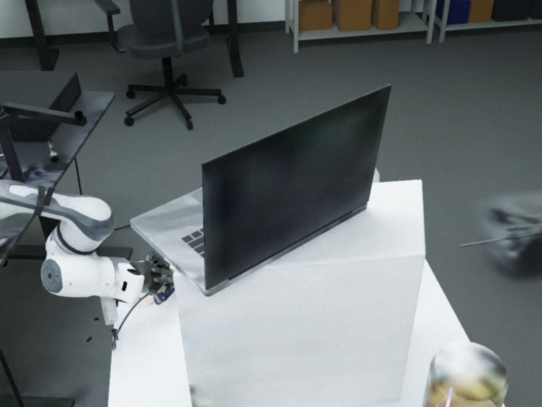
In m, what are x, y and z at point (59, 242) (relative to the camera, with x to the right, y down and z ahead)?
(-0.450, 0.083, 1.326)

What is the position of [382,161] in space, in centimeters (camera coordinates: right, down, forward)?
(59.2, -22.0, 330.2)

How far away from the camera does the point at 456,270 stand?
102.49 inches

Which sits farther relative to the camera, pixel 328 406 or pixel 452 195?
pixel 452 195

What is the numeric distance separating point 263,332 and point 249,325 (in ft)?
0.112

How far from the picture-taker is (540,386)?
2119 millimetres

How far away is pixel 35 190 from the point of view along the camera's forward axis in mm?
1267

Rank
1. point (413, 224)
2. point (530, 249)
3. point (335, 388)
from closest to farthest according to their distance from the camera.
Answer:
point (413, 224), point (335, 388), point (530, 249)

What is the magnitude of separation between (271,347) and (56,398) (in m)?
1.143

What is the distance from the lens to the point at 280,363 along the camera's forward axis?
1.192 metres

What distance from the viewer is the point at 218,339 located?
3.723ft

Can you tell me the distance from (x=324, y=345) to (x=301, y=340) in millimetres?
47

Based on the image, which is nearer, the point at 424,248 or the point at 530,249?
the point at 424,248

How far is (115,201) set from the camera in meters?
3.046

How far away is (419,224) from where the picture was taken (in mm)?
1129

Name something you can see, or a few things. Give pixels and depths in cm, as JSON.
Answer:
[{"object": "laptop", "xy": [324, 190], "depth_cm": 104.2}]

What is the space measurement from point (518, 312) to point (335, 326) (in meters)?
1.516

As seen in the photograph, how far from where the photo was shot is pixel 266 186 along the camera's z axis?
3.055 ft
